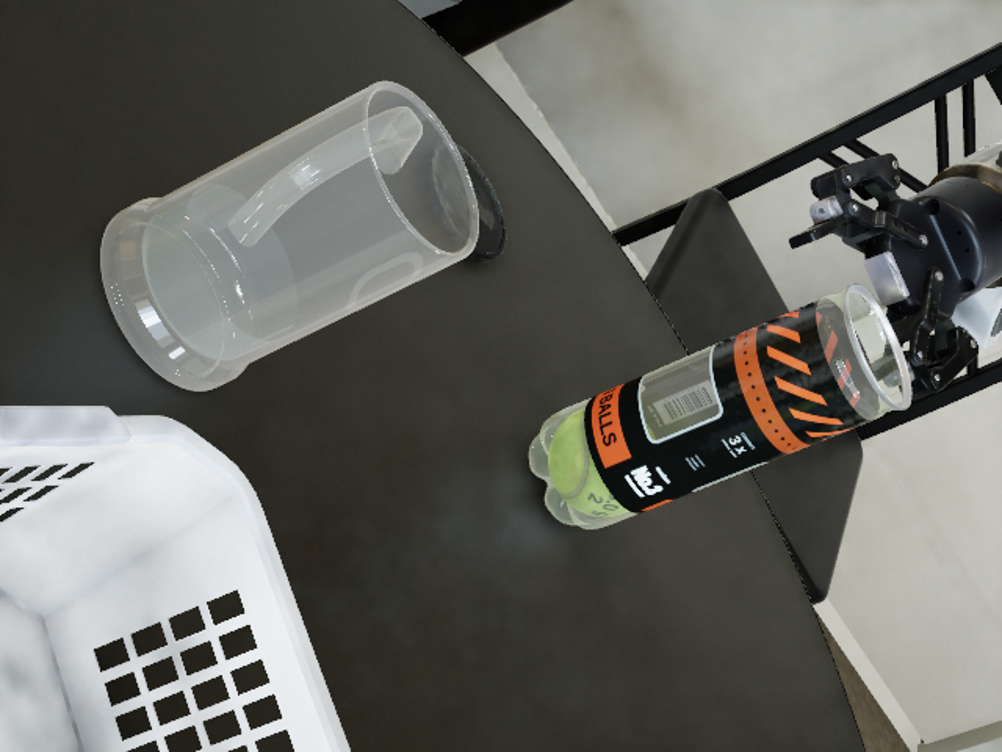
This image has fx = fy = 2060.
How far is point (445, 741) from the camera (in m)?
1.02
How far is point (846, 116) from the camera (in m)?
3.12
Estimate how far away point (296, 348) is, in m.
1.04
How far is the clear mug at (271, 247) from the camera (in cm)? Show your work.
Physical size ≈ 17.2 cm
Edges: (118, 324), (459, 153)
Apparent size = √((459 - 118)² + (324 - 153)²) = 381 px
Distance from the camera = focal length × physical size / apparent size = 2060 × 17.2 / 381 = 93.0 cm
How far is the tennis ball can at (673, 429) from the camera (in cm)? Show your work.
Physical size ≈ 21.7 cm
Edges: (546, 482), (896, 339)
Apparent size = √((896 - 546)² + (482 - 339)²) = 378 px
Distance from the camera = focal length × physical size / apparent size = 2060 × 21.7 / 378 = 118.3 cm
